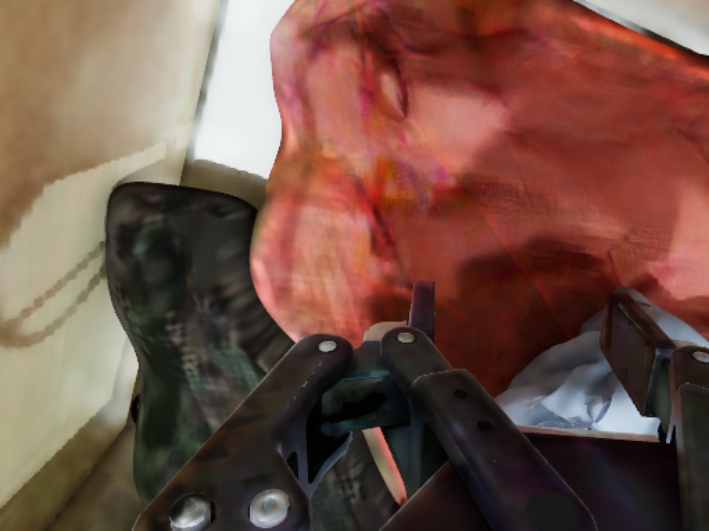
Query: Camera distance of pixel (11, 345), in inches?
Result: I'd estimate 8.5 inches.
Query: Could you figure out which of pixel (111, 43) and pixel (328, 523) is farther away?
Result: Pixel (328, 523) lies farther out.
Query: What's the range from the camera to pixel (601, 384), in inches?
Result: Close to 7.2 inches.
